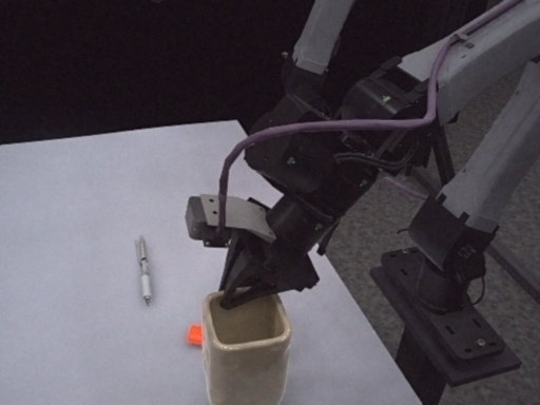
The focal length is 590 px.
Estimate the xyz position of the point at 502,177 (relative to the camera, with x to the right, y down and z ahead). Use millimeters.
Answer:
(255, -27, 646)

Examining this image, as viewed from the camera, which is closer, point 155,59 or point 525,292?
point 525,292

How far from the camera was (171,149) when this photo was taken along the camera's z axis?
1118mm

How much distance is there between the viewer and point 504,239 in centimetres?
199.0

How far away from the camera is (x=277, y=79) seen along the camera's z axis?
218.4 centimetres

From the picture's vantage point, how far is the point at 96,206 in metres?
0.955

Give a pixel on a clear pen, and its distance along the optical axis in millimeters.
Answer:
[146, 280], 806 millimeters

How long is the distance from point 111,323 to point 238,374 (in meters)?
0.251

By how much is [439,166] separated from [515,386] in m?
0.854

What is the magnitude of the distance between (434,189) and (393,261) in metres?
1.402

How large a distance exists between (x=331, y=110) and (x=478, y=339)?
67.51 inches

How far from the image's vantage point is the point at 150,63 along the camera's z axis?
1955 millimetres

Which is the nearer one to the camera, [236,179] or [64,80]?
[236,179]

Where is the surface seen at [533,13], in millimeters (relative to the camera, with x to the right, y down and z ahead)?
(241, -173, 538)

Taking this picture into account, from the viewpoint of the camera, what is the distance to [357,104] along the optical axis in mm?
543

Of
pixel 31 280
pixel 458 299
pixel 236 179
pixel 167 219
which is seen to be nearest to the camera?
pixel 458 299

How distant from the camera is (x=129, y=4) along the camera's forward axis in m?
1.822

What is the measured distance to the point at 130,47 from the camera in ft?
6.245
